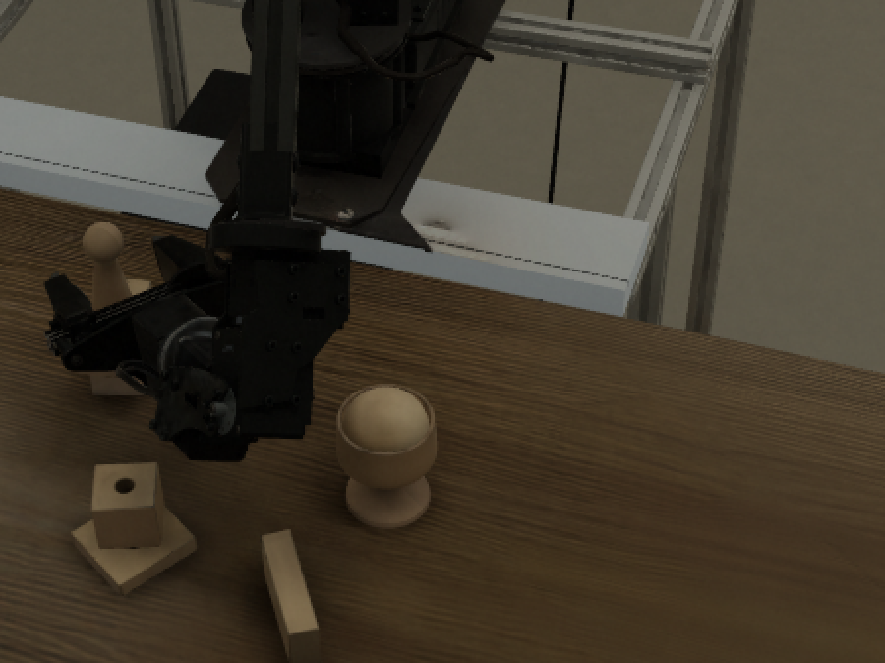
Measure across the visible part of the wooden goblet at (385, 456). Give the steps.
True size ≈ 4.7 cm
Edges: (338, 456), (436, 456)
Size in the image = 436 - 338 = 98 px
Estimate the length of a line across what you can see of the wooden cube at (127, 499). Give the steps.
True size ≈ 4.1 cm
Edges: (127, 464), (127, 548)
Size in the image = 548 - 464 = 84 px
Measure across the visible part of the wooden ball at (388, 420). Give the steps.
True size ≈ 4.1 cm
Edges: (342, 420), (428, 420)
Size in the image = 428 - 342 = 86 px
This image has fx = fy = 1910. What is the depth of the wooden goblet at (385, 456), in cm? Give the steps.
Depth = focal length * true size / size in the image = 1910 * 4.7 / 98 = 91.6 cm
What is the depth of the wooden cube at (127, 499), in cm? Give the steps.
Depth = focal length * true size / size in the image = 1910 * 4.1 / 84 = 93.2 cm
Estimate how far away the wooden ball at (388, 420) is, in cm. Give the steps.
Depth = focal length * true size / size in the image = 1910 * 4.1 / 86 = 91.1 cm
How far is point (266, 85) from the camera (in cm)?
82.5
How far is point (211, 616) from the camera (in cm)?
90.7
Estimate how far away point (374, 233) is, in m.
1.111
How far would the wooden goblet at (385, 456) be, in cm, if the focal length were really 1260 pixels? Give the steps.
Depth = focal length * true size / size in the image = 1260 * 4.7 / 98 = 60.4 cm
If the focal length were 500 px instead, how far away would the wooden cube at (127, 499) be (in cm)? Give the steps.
Depth = focal length * true size / size in the image = 500 * 4.1 / 84 = 24.4 cm
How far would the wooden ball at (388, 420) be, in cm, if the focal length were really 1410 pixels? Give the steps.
Depth = focal length * true size / size in the image = 1410 * 4.1 / 86 = 67.2 cm
